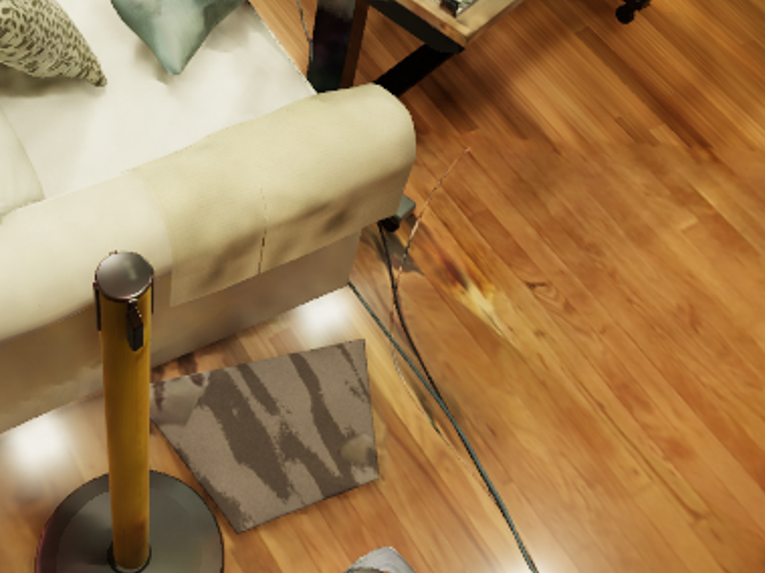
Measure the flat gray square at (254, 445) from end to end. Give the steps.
Actual size ~ 40.4 cm
Opposite edges: (181, 461), (373, 420)
Size in pixels = sqrt((373 - 181)**2 + (461 - 420)**2) = 196 px
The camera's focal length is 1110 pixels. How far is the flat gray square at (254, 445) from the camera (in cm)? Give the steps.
Distance from the camera = focal length * actual size / size in pixels = 1110 * 40.4 / 196 = 228.8 cm
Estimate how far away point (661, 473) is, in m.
2.32
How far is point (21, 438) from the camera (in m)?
2.26
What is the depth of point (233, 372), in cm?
235.9
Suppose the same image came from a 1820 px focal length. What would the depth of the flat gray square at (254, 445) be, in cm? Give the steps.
Distance from the camera = focal length * actual size / size in pixels = 1820 * 40.4 / 196 = 375.1 cm
